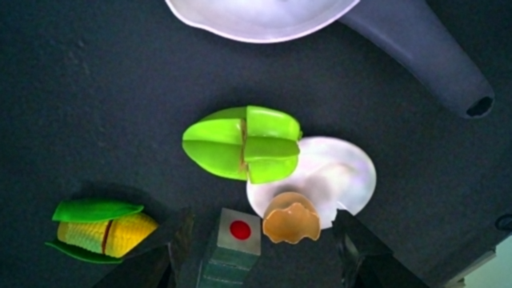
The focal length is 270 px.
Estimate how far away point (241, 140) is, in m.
0.158
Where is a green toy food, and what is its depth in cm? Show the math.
Location: (263, 137)
Edge pixels: (245, 144), (299, 147)
Size in the image = √((299 − 245)² + (147 − 144)²) = 54 px
Actual size ≈ 3.0 cm
Distance = focal length × actual size / size in the image = 270 × 3.0 / 54 = 15.0 cm
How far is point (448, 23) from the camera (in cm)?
15.4
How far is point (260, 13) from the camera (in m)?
0.142
